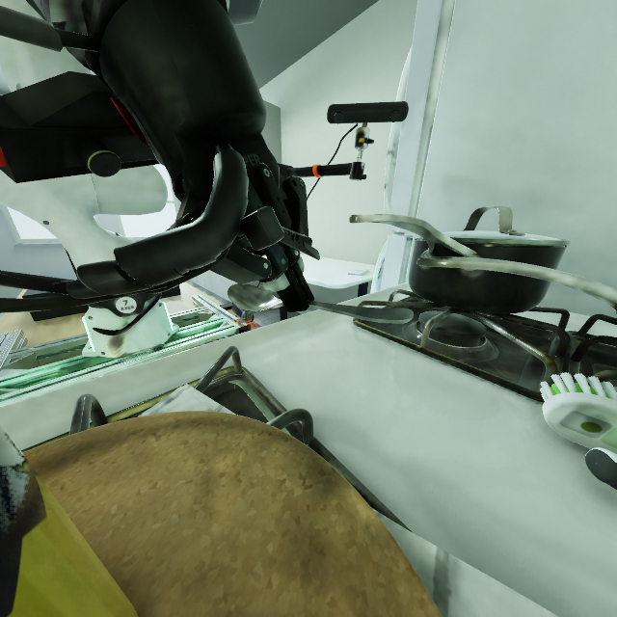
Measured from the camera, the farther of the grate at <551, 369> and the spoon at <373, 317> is the grate.
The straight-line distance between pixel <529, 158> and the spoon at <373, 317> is 47.3 cm.
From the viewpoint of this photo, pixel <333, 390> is 19.1 cm away.
